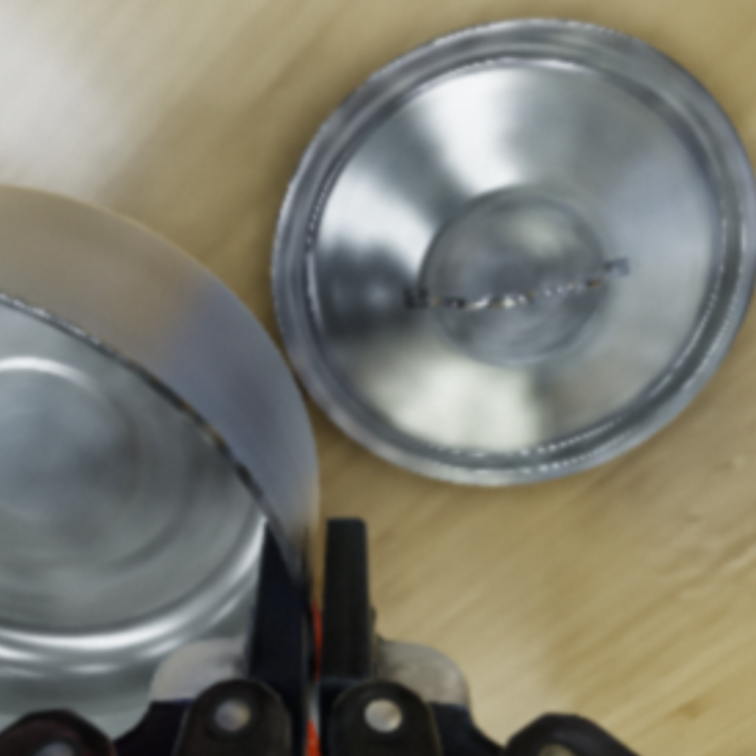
the pot lid at (551, 312) alignment move from the gripper axis (inches; positive means right and down) ... [2.3, -0.4]
end effector advance needed to reach the pot lid at (551, 312) (inches) ... 3.5
